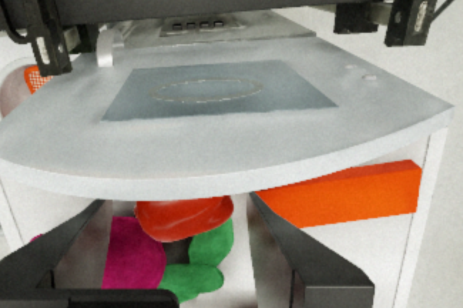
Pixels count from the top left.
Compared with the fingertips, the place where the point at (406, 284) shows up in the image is lower.
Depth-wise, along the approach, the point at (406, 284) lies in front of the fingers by 2 inches.
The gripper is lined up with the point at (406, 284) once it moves 6 inches right and 3 inches down.
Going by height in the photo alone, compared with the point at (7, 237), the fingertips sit higher.
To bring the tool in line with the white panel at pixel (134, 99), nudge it left.
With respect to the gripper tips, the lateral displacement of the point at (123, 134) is 1 inch left.
